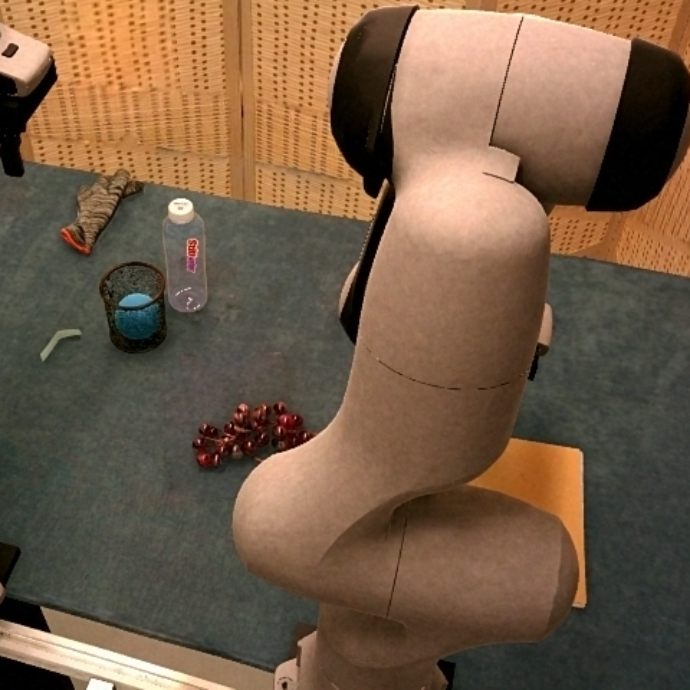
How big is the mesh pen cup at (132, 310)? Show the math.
Actual size ≈ 12.5 cm
Edges: (131, 261), (134, 353)
Apparent size = √((134 - 131)² + (353 - 261)²) = 92 px
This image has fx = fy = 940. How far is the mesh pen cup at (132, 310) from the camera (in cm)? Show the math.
Distance = focal length · actual size / apparent size = 940 · 12.5 / 92 = 127.7 cm
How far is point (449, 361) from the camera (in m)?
0.540
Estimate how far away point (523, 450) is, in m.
1.153
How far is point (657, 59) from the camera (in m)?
0.528
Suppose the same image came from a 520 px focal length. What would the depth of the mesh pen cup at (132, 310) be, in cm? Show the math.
Distance = focal length · actual size / apparent size = 520 · 12.5 / 92 = 70.7 cm
